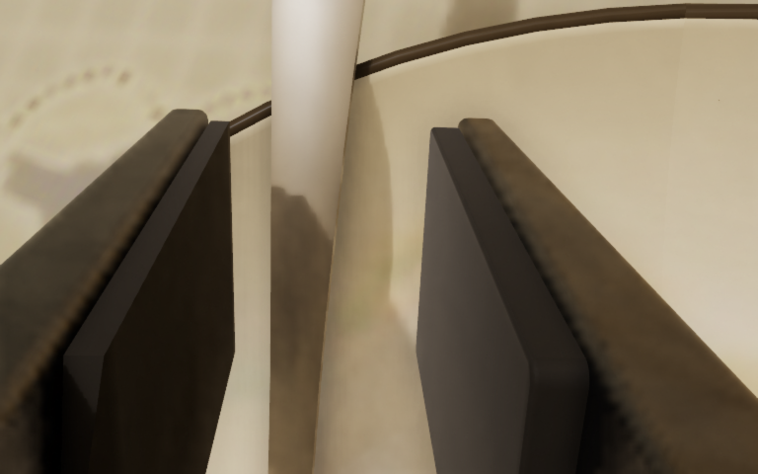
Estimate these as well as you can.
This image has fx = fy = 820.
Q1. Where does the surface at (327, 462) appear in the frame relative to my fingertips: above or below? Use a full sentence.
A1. The surface at (327, 462) appears below the fingertips in the frame.

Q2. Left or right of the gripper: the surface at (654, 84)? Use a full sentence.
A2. The lateral correction needed for the surface at (654, 84) is to the right.

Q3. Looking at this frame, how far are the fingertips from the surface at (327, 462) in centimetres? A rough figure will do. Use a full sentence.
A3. The distance separating the surface at (327, 462) from the fingertips is 4cm.

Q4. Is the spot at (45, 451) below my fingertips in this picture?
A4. Yes.

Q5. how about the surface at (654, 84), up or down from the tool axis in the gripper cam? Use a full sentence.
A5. Per the wrist feed, pointing the jaws at the surface at (654, 84) needs a move up.

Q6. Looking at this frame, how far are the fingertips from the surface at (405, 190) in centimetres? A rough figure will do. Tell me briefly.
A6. Straight-line range from the fingertips to the surface at (405, 190): 2cm.

